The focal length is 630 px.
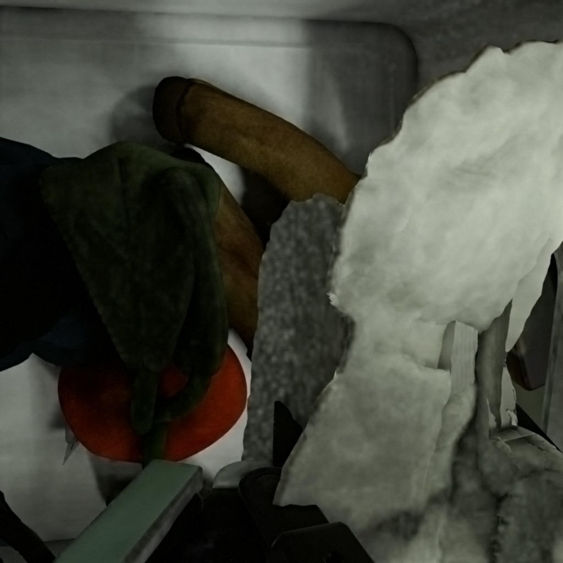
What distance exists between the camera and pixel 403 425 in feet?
0.362

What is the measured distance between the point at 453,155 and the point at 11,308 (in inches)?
6.90

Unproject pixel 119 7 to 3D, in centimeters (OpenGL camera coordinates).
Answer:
(-7.1, 12.0, -27.4)

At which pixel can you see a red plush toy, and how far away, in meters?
(159, 334), 0.222 meters

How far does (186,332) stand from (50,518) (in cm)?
17.0

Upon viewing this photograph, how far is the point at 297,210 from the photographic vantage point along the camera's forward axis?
139 mm

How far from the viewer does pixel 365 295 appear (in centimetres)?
10.2

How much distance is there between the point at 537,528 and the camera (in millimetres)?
116

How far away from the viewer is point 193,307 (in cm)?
22.5

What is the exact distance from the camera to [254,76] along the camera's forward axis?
0.296 metres

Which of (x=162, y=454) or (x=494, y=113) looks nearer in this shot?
(x=494, y=113)

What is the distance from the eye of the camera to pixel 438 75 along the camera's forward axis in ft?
0.954

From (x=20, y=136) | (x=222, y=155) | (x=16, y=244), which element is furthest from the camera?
(x=20, y=136)

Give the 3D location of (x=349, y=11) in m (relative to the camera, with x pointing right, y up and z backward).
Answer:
(0.030, 0.120, -0.279)

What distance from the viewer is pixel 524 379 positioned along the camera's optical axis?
1.218ft

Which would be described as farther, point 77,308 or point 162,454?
point 162,454

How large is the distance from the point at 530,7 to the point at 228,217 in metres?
0.145

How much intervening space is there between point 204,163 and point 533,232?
19.2cm
